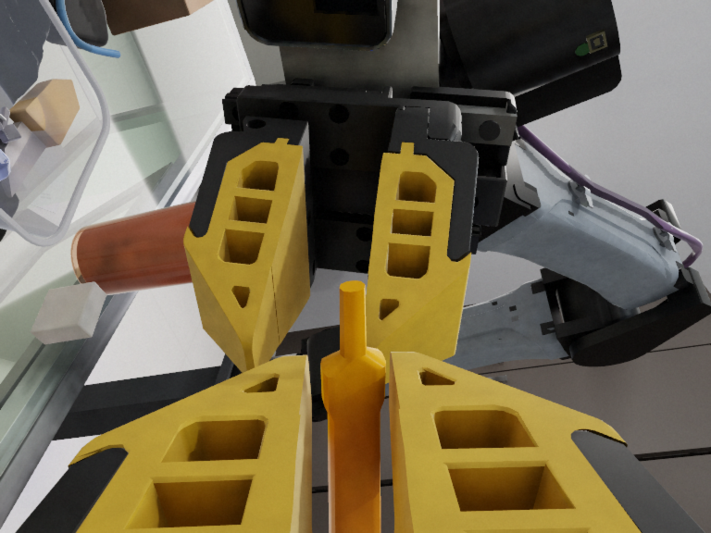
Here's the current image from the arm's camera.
The range from the camera to the small pale block located at <59, 323> is 35.8cm.
The range from the camera to the surface at <511, 104> is 18.3cm.
A straight line from the small pale block located at <59, 323> to the surface at <346, 494> would be 31.6cm long.
Taking depth into account, the surface at <276, 121> and the surface at <492, 487> are 13.8cm apart.
The scene depth at the surface at <355, 249> is 21.4cm.
Relative to the camera, the surface at <492, 487> sits at a depth of 6.5cm.
